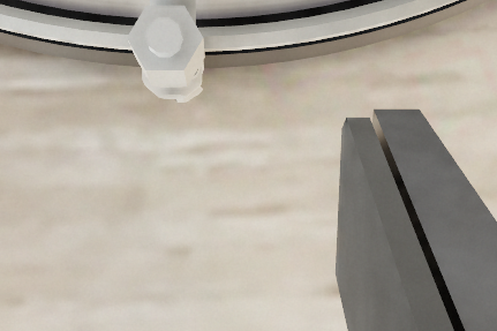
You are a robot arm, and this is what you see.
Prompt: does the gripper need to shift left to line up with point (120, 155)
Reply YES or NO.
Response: YES

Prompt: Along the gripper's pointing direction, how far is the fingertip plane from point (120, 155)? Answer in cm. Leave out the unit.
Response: 9.1

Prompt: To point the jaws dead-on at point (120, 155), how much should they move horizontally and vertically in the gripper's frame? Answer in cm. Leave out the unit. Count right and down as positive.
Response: -1.3, 4.2

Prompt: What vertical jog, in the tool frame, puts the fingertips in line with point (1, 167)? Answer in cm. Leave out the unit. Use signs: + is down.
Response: 4.5

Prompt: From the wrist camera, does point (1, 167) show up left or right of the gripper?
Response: left

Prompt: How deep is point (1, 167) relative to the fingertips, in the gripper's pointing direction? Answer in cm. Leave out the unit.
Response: 9.0

